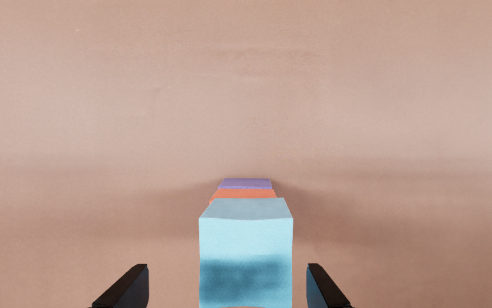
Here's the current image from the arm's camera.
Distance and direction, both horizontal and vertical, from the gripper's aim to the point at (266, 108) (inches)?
right by 1.4 in, up by 4.8 in
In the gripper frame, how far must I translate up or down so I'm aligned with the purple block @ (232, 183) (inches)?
up by 1.2 in
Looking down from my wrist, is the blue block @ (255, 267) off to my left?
no
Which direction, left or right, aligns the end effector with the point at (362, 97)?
right
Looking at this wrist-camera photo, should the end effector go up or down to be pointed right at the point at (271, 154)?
up
